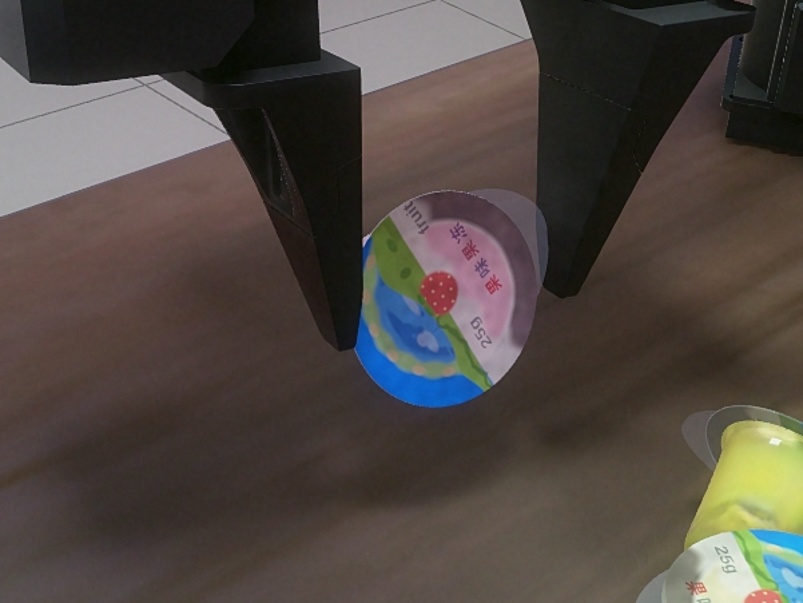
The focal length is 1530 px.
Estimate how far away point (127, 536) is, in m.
0.349
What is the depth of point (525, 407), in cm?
40.7
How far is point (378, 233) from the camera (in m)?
0.335
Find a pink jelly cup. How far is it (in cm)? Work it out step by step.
Pixel: (432, 252)
Endpoints: (442, 406), (460, 191)
Span in the image = √((460 − 442)² + (406 − 191)²) = 216 px
True span ≈ 4.9 cm
Depth = focal length × true span / span in the image = 1530 × 4.9 / 216 = 34.7 cm
